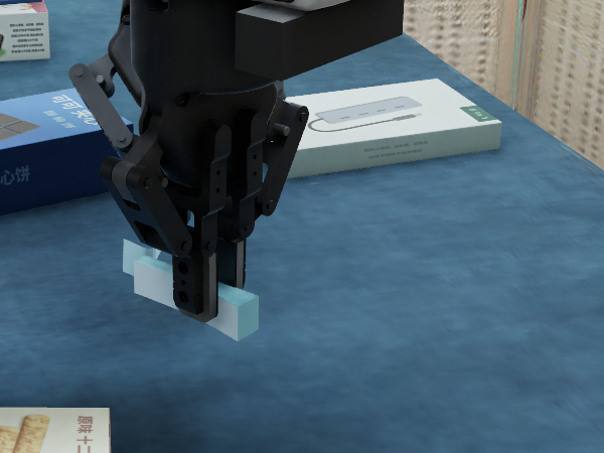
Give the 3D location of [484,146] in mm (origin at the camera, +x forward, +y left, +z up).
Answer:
(1119, -143, 63)

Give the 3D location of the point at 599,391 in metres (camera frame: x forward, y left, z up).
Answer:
(0.793, -0.163, -0.090)

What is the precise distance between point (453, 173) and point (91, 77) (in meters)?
0.366

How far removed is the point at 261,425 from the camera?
0.749 meters

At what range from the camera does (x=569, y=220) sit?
1.004 meters

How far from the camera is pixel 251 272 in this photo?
2.999 ft

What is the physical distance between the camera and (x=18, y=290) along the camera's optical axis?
88.1 cm

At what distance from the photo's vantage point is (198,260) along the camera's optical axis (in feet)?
2.268

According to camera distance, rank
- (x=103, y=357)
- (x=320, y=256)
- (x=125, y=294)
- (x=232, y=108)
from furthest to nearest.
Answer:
(x=320, y=256), (x=125, y=294), (x=103, y=357), (x=232, y=108)

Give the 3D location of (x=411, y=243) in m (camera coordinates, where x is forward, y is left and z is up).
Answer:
(0.962, -0.074, -0.011)

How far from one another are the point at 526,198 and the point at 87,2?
25.25 inches

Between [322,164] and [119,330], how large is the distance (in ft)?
0.922

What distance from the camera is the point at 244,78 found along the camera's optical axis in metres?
0.636

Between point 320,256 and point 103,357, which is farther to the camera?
point 320,256

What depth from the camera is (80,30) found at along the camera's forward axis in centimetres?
140.0

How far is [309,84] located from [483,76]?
0.645m

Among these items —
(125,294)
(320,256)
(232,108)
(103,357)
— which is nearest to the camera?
(232,108)

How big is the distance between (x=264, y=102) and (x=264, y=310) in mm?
207

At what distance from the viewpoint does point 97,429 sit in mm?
647

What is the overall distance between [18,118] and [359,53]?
0.430m

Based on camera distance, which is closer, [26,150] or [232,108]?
[232,108]

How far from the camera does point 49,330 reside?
32.86 inches

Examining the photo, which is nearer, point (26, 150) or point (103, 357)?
point (103, 357)
